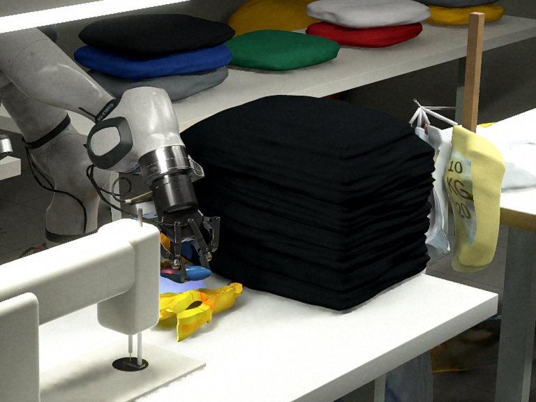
Compared to 0.2m, is the yellow printed plastic bag near [472, 244] wider?
no
How far away from the viewer does the yellow printed plastic bag near [472, 244] sit? Round it.
3.2m
wondering how long the yellow printed plastic bag near [472, 244] is
Round it.
0.3m
